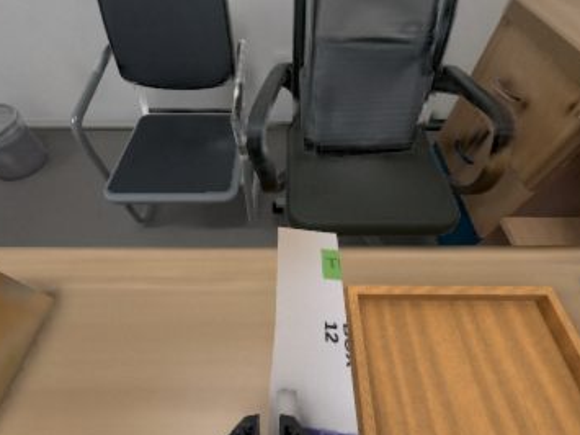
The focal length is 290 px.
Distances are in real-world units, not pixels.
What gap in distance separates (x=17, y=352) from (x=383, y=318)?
0.32 meters

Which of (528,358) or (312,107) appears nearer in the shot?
(528,358)

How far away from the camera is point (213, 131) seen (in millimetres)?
1055

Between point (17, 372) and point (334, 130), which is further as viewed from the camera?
point (334, 130)

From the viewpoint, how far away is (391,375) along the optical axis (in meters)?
0.24

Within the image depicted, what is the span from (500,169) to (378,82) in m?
0.37

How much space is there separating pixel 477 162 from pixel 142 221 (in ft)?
4.08

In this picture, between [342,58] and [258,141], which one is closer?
[258,141]

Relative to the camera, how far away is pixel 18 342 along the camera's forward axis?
0.25 m

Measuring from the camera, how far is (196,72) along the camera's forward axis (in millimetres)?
963

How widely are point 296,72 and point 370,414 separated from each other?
0.82m

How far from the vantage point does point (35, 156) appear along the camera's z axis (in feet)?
4.39

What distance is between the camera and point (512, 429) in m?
0.22

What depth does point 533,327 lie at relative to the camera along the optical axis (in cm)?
26.3

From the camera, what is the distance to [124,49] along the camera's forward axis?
0.91 metres

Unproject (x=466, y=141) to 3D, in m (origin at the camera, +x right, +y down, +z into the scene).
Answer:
(0.601, -0.260, 0.956)

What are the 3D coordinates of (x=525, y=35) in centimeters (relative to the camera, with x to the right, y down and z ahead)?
(60.3, -46.7, 70.9)
